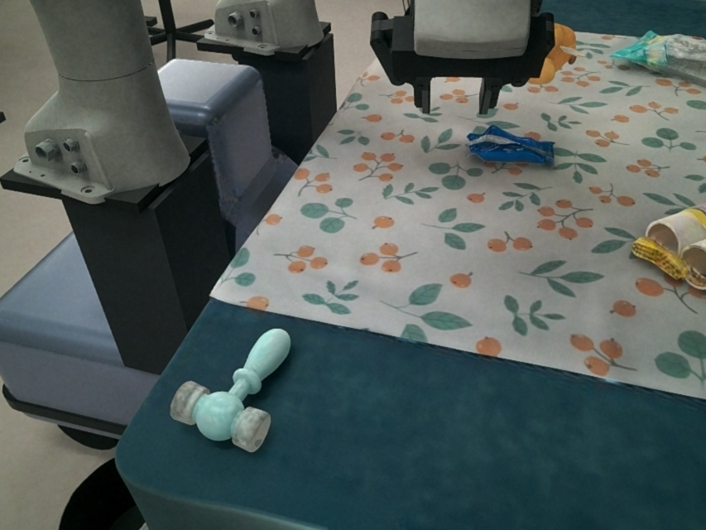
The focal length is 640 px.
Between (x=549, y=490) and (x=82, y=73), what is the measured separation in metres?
0.640

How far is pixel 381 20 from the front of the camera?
47.0 cm

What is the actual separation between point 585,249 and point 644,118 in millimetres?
365

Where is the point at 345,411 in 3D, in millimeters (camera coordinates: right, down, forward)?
(-6, 125, 544)

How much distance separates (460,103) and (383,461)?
658 millimetres

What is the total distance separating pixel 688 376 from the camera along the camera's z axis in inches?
22.01

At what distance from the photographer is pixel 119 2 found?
0.697m

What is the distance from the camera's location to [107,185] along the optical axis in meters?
0.790

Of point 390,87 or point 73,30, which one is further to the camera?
point 390,87

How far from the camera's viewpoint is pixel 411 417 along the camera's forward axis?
53.7cm

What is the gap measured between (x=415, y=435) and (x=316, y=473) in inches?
3.40

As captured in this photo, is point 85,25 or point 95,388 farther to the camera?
point 95,388

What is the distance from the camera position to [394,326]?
0.620m

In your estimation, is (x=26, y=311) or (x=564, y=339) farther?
(x=26, y=311)

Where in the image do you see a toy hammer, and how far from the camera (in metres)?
[185,406], 0.511 metres

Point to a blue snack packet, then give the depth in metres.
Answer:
[515, 146], 0.847 metres

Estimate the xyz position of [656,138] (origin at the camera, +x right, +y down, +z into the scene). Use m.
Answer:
(0.435, -0.181, 0.897)

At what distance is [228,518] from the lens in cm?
49.0

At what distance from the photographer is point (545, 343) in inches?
23.48
